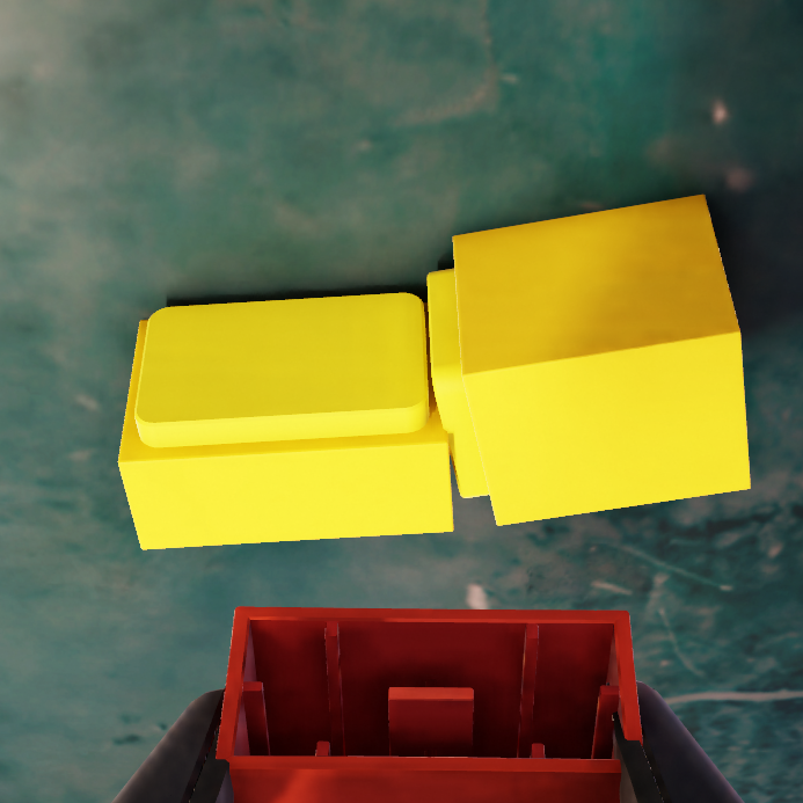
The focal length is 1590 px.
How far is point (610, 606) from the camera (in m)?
0.305
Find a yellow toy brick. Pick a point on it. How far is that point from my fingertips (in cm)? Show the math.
Where the fingertips would meet: pixel (430, 763), depth: about 13.4 cm
Yellow toy brick: pixel (196, 422), depth: about 22.7 cm
Forward = object depth - fingertip depth = 22.7 - 13.4 = 9.3 cm
Right of the fingertips: about -3.3 cm
Down from the fingertips: about -2.9 cm
Straight-line distance = sqrt(forward^2 + right^2 + down^2) = sqrt(9.3^2 + (-3.3)^2 + (-2.9)^2) = 10.3 cm
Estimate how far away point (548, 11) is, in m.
0.216
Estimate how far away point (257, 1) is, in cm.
21.3
